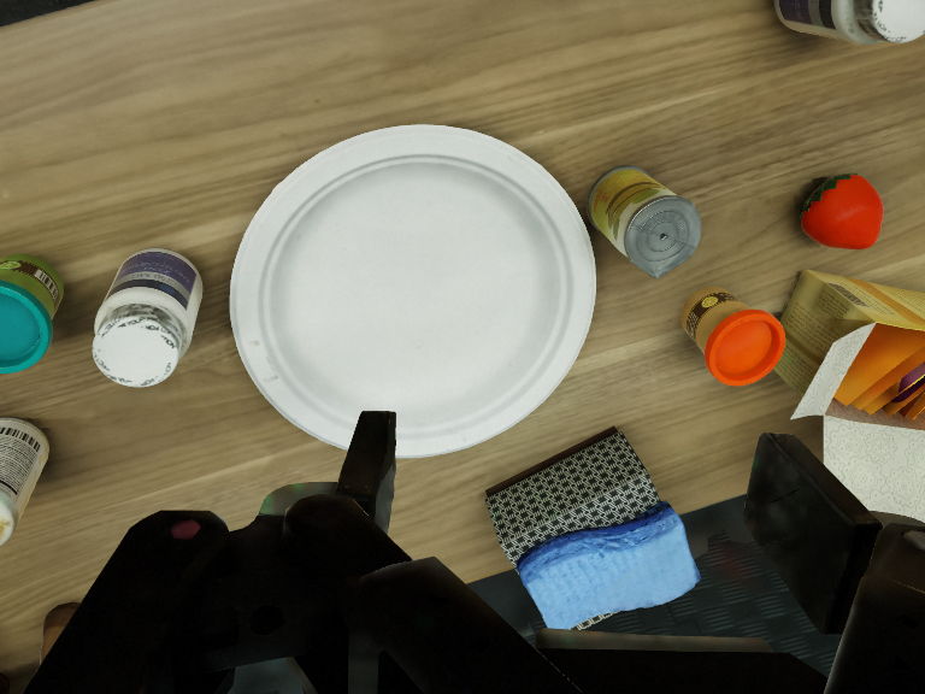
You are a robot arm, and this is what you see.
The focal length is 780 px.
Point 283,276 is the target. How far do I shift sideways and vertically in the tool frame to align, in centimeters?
Go 12.4 centimeters left and 3.7 centimeters down.
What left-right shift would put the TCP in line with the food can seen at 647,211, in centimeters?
Estimate: 7.8 centimeters right.
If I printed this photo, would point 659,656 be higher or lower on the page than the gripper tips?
In the photo, point 659,656 appears lower than the gripper tips.
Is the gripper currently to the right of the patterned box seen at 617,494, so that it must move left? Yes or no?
no
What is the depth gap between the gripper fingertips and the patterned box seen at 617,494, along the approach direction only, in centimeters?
Around 29.1 centimeters forward.
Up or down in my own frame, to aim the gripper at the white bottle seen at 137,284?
Shift down.
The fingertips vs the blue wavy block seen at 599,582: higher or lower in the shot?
The fingertips are higher in the shot.
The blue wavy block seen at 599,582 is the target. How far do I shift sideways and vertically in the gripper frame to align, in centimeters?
It's 7.1 centimeters right and 24.3 centimeters down.
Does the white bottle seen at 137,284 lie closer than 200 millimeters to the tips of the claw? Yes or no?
no
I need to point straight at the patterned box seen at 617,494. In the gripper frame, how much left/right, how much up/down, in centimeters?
You'd move 8.3 centimeters right and 18.6 centimeters down.
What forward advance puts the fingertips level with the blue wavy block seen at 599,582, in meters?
Close to 0.275 meters.
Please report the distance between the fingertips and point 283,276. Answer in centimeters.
roughly 31.6 centimeters
